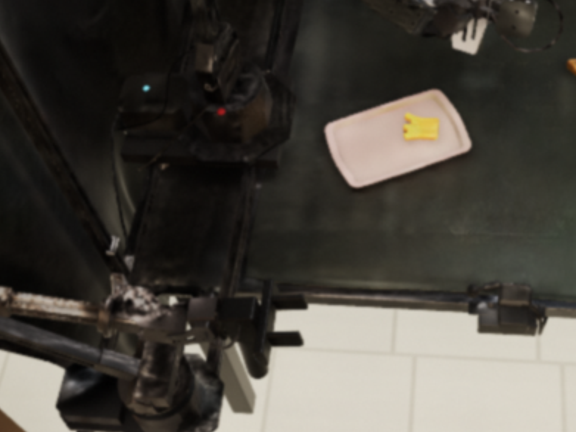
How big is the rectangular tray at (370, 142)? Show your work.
True size ≈ 22.4 cm
Opposite edges: (333, 159), (459, 117)
Apparent size = √((459 - 333)² + (159 - 117)²) = 133 px
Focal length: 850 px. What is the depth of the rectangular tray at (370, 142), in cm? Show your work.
Depth = focal length × true size / apparent size = 850 × 22.4 / 133 = 143.2 cm
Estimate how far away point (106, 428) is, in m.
1.21
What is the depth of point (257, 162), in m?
1.41
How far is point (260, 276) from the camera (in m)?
1.33
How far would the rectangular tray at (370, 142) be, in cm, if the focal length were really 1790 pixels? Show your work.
Depth = focal length × true size / apparent size = 1790 × 22.4 / 133 = 301.5 cm
